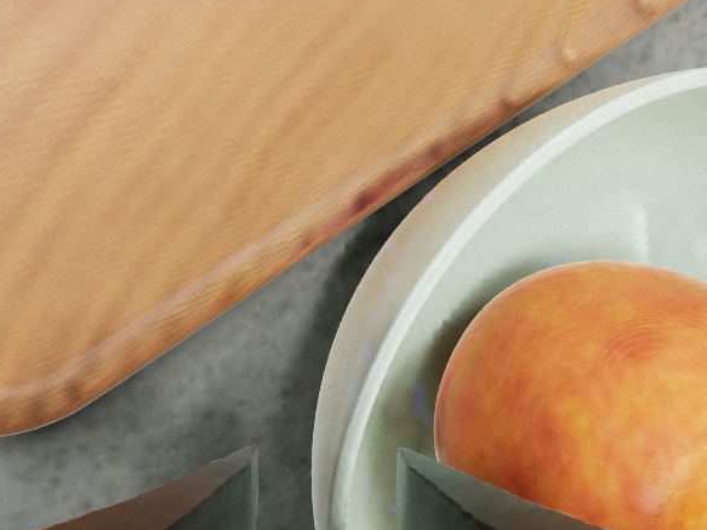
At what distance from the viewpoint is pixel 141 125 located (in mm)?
120

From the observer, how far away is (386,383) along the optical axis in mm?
170

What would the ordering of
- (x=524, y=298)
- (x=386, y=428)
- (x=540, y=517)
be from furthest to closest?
(x=386, y=428), (x=524, y=298), (x=540, y=517)

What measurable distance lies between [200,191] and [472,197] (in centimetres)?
5.0

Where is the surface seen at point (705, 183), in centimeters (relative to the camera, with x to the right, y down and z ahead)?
(8.4, -1.9, 17.1)

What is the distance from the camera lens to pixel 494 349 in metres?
0.144

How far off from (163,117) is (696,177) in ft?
0.409

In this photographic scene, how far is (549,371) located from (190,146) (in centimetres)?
7.8

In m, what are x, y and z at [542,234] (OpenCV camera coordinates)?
(0.048, -0.008, 0.180)

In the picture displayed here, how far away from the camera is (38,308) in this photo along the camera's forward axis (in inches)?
4.73

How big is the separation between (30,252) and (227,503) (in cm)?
5.6

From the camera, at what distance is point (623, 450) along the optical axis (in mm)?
120

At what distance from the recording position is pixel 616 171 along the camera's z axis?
0.559 feet

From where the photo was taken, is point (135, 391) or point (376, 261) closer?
point (376, 261)

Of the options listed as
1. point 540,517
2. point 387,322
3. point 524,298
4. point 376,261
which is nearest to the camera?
point 540,517

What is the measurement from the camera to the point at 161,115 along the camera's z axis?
12.1cm

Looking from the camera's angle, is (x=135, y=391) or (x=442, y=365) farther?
(x=442, y=365)

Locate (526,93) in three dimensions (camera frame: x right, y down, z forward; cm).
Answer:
(3.7, -3.6, 15.1)

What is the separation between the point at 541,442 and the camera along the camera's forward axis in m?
0.127

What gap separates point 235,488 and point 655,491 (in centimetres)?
7.0

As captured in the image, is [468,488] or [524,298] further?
[524,298]

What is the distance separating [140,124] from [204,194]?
17 millimetres

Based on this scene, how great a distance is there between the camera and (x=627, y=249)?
0.618ft
